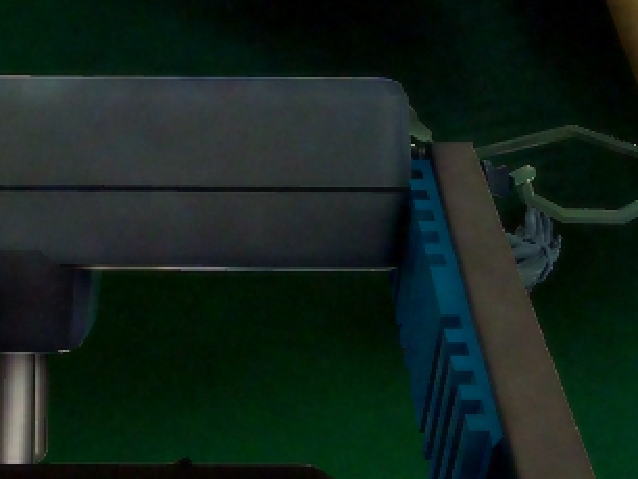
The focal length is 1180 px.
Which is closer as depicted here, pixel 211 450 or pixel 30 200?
pixel 30 200

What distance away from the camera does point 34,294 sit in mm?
145

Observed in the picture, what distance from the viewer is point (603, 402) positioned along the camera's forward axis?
39.3 centimetres

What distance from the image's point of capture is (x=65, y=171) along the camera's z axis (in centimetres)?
14.4

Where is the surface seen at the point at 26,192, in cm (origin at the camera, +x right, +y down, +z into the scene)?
(-3.6, -0.6, 14.3)

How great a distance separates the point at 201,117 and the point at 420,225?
3.0cm

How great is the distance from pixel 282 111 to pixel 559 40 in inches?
11.97

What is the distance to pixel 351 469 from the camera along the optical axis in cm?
37.8

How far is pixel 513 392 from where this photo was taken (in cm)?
12.3

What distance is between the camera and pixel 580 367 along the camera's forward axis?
39.6 centimetres

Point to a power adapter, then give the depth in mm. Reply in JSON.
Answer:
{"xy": [115, 167], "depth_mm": 144}

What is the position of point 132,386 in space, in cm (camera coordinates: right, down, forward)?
(-6.0, 4.7, 37.8)

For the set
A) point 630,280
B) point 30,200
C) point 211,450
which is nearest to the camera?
point 30,200

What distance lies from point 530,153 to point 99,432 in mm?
175

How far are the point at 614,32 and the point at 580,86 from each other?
0.026 meters

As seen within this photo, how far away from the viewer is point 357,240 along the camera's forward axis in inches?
5.84

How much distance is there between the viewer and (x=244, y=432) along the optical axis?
37.8cm

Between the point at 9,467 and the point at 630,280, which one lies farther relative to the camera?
the point at 630,280
